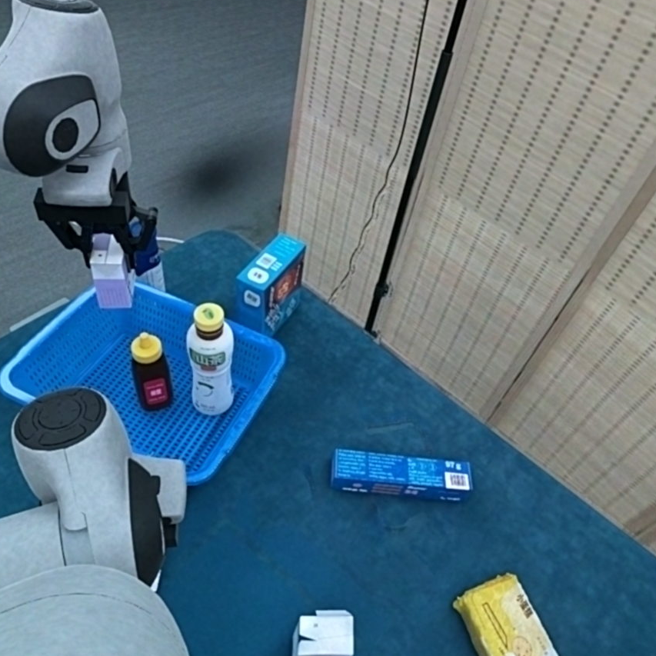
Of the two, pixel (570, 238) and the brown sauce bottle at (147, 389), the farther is pixel (570, 238).
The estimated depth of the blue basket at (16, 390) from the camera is 0.792 m.
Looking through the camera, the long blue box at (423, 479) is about 0.851 m away.
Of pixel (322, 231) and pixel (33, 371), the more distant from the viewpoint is pixel (322, 231).
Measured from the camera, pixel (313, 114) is 1.596 m away.
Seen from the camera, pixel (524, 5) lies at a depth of 1.049 m.
